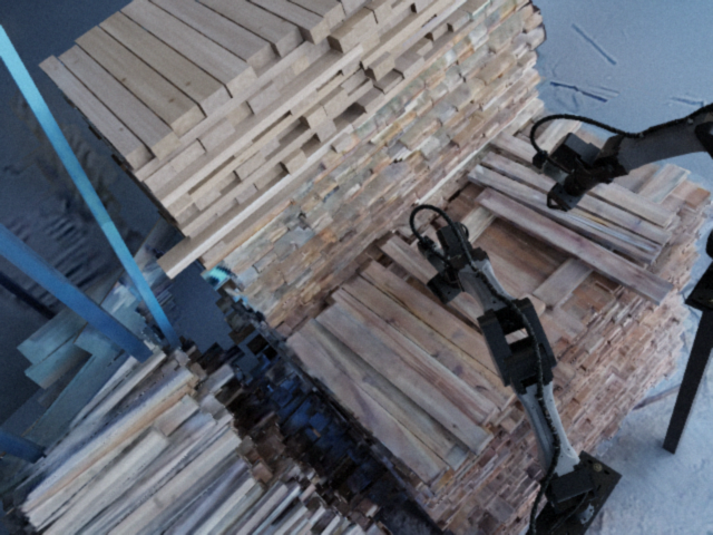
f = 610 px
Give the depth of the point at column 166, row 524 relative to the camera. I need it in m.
1.58 m
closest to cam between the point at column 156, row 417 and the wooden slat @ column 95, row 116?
the wooden slat @ column 95, row 116
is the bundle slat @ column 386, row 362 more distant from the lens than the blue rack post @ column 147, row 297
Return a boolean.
false
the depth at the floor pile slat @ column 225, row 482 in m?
1.59 m
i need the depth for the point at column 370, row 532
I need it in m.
1.52 m
